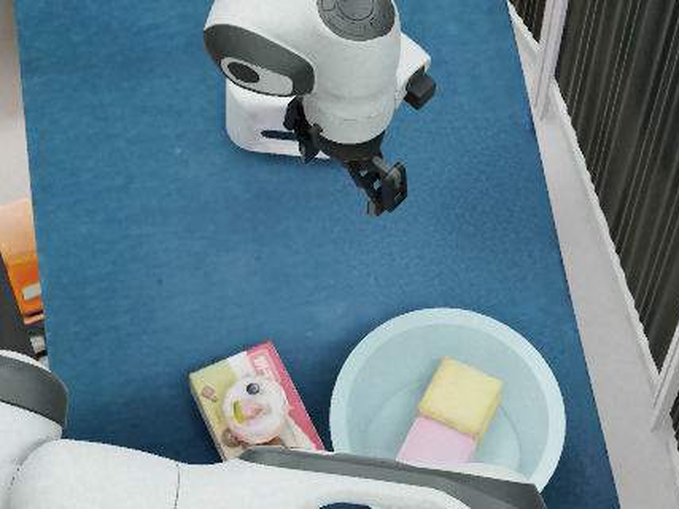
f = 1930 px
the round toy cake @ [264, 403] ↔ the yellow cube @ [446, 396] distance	0.20 m
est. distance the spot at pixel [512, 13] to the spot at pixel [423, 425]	1.20 m
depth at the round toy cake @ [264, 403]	2.07 m
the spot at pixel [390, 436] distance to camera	2.14 m
